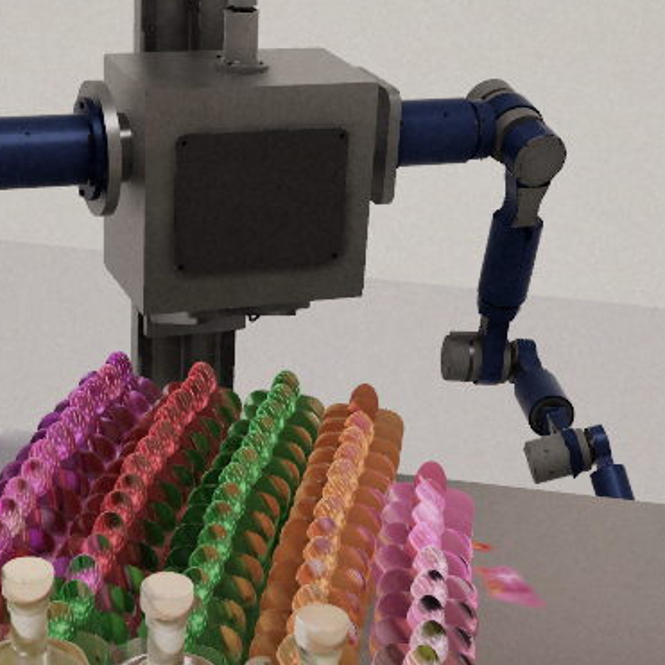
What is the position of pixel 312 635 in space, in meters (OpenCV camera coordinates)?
(-0.012, 0.180, 0.966)

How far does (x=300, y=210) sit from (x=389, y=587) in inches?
32.63

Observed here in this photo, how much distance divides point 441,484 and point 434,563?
142 mm

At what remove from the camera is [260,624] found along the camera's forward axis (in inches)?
44.71

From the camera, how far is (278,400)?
143.6 cm

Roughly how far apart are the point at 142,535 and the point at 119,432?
0.187 meters

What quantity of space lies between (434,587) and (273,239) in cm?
86.3

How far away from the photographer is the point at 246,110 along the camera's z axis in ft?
6.176

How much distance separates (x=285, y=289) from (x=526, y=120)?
14.81 inches

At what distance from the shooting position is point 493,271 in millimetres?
2138

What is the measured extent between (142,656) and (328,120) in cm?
100.0

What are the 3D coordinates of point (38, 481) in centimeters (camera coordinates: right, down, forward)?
(-22.9, 11.6, 127.5)

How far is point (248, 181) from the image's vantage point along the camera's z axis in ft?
6.270

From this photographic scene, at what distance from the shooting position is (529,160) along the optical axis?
2.048 m

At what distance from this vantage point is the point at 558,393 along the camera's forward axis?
208.7 centimetres

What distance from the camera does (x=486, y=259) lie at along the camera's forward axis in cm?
214.4

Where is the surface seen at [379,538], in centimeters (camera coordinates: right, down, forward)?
(3.6, 15.9, 126.5)

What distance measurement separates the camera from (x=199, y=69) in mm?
1937
